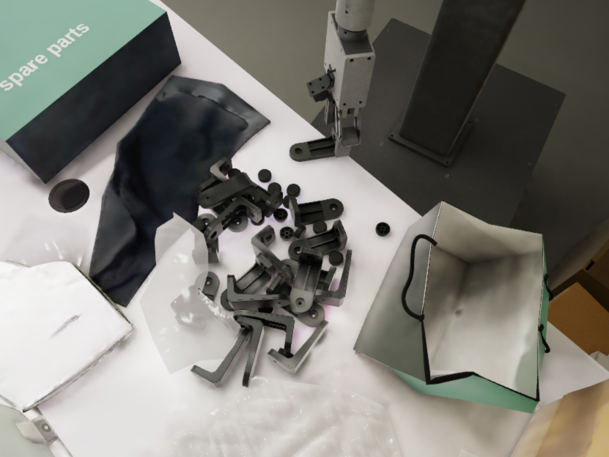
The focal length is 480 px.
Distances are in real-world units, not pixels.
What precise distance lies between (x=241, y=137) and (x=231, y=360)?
38.7cm

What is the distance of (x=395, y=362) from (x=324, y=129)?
85.2 centimetres

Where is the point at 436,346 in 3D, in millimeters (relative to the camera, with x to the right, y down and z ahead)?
(188, 168, 674)

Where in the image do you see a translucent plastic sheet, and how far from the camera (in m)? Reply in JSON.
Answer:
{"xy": [173, 318], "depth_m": 0.634}

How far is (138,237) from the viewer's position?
734 mm

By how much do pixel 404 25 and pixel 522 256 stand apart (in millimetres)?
1088

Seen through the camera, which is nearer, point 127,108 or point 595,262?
point 127,108

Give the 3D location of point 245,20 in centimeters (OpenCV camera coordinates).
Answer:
(-24.7, -88.4, 205.9)

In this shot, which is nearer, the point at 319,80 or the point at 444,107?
the point at 319,80

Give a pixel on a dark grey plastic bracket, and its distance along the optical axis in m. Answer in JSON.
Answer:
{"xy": [307, 154], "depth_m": 0.815}

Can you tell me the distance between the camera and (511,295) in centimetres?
59.3

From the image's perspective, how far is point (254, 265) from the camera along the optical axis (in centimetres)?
71.0

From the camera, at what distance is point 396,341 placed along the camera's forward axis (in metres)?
0.53

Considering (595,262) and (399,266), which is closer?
(399,266)

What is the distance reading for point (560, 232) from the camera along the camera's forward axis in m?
1.63

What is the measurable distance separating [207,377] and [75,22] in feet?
1.96

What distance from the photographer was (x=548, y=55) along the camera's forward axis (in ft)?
6.70

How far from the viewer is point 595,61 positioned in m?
2.04

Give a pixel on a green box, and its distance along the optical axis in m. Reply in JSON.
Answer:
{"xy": [77, 131], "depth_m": 0.775}

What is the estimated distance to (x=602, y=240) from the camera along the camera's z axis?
1.12 meters
